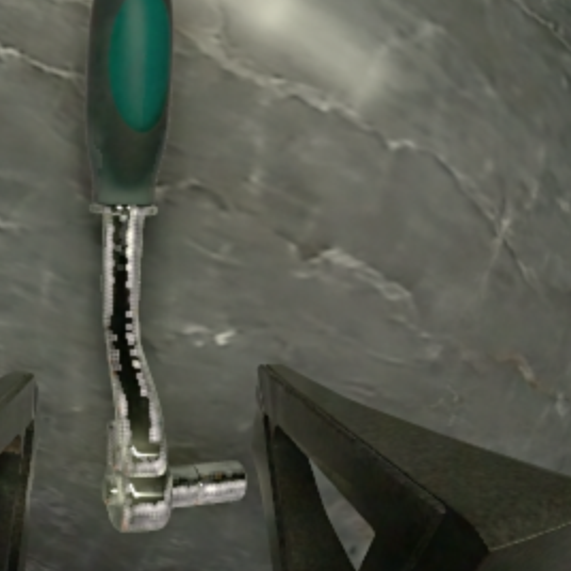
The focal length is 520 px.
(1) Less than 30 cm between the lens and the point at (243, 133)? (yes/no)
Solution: yes
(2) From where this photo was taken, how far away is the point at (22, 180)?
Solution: 11.5 cm
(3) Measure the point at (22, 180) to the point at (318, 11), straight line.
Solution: 9.2 cm
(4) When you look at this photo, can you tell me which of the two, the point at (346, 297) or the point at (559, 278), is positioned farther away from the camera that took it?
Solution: the point at (559, 278)
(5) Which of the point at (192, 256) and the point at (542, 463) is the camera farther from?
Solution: the point at (542, 463)
